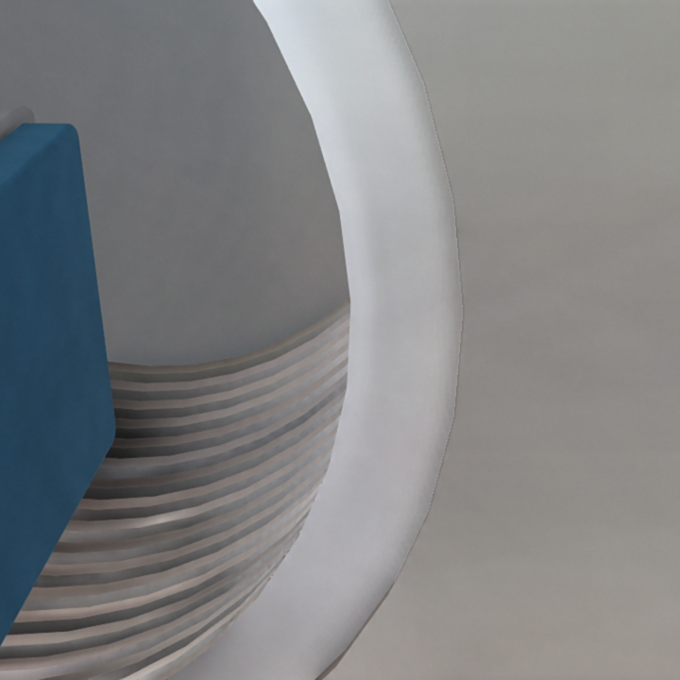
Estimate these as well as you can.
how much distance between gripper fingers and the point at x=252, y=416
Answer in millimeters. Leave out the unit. 89
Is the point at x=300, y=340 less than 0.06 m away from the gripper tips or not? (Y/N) N
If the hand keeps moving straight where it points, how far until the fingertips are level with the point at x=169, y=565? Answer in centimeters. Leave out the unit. 3.6
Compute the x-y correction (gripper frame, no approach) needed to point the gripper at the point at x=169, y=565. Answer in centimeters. left 3.2, down 4.5
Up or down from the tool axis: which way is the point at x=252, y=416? down
